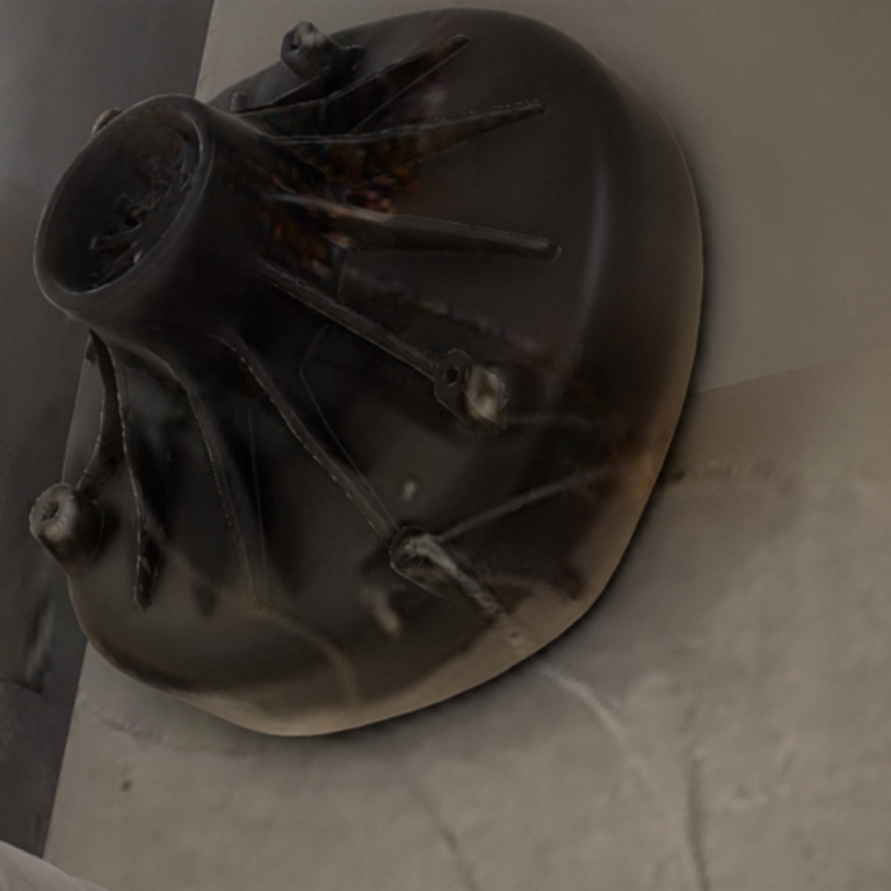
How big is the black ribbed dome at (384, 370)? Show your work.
Physical size: about 8.4 cm
Edges: (82, 367), (690, 375)
Size in the image = sqrt((690 - 82)^2 + (375 - 367)^2) = 608 px
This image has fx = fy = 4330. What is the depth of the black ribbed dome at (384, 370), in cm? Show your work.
Depth = focal length * physical size / size in the image = 4330 * 8.4 / 608 = 59.8 cm
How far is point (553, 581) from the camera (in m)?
0.557
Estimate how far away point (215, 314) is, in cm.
56.3
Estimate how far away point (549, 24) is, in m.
0.597
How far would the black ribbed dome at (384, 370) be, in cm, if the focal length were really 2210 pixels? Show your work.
Depth = focal length * physical size / size in the image = 2210 * 8.4 / 608 = 30.5 cm
